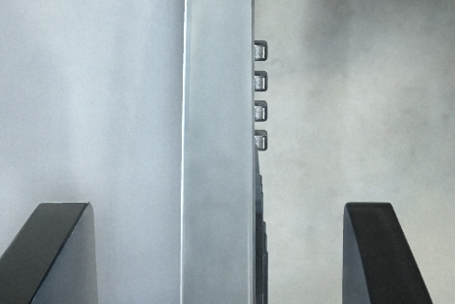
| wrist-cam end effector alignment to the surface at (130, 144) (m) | 0.016 to the left / 0.009 up |
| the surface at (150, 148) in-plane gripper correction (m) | 0.013 to the left / 0.009 up |
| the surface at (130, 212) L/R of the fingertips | left |
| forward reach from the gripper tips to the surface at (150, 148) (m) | 0.022 |
